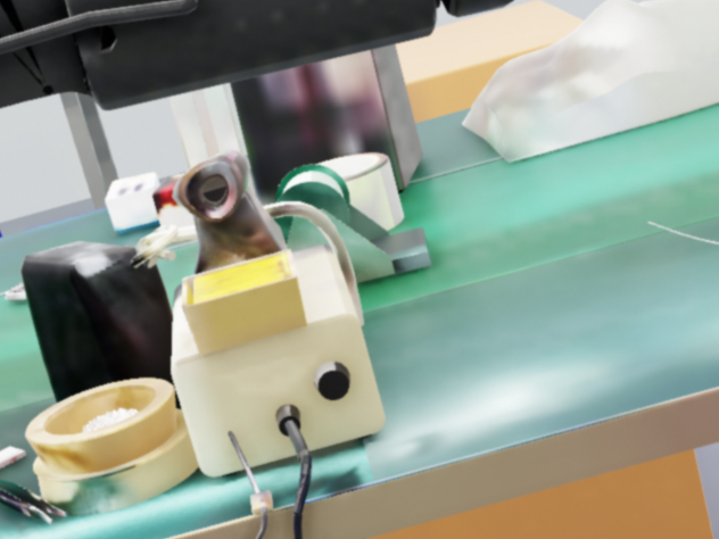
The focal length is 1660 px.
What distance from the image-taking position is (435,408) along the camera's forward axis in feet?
3.357

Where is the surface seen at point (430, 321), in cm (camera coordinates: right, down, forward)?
(5.1, 3.7, 118.7)

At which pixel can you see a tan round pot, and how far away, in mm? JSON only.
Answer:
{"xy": [145, 442], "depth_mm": 1007}

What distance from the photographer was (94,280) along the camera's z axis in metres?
1.099

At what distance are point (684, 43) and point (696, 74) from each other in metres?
0.038

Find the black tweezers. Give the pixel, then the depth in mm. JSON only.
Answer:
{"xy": [1, 490], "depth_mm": 1044}

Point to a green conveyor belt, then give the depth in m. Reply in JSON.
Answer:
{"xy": [502, 227], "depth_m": 1.372}

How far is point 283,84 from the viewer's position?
156.6 cm

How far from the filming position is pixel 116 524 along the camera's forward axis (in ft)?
3.197

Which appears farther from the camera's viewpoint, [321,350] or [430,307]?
[430,307]

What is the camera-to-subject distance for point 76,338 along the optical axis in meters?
1.126

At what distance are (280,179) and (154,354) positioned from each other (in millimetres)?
491

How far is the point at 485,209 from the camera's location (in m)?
1.441

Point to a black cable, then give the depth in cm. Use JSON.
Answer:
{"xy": [303, 491], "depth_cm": 92.7}

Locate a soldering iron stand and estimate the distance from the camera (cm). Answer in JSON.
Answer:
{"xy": [239, 218], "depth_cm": 102.7}

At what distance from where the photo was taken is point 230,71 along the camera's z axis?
21.94 inches

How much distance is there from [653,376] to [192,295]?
282mm

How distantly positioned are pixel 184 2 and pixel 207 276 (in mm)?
503

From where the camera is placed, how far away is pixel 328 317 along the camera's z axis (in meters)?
0.976

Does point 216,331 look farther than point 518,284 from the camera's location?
No

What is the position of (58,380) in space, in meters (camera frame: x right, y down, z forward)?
(-0.212, 0.078, 1.167)

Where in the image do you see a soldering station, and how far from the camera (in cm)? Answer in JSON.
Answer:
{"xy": [322, 386], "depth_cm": 97.1}

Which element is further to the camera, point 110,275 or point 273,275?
point 110,275
